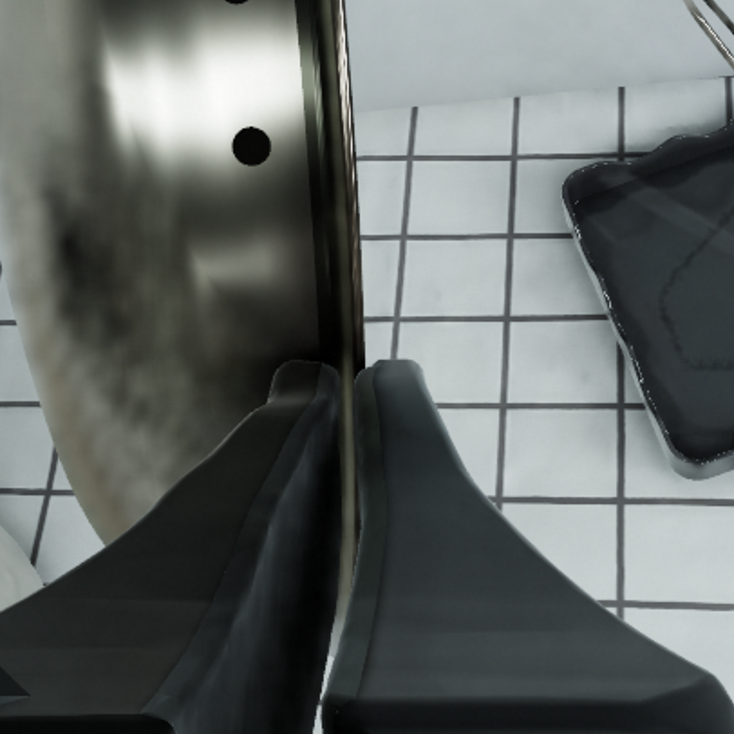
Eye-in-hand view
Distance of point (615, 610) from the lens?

460 mm.

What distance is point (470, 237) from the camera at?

535 mm.

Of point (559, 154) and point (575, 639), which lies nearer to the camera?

Point (575, 639).

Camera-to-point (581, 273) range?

517 mm.

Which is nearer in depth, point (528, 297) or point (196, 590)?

Point (196, 590).

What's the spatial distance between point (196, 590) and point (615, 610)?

397 mm.

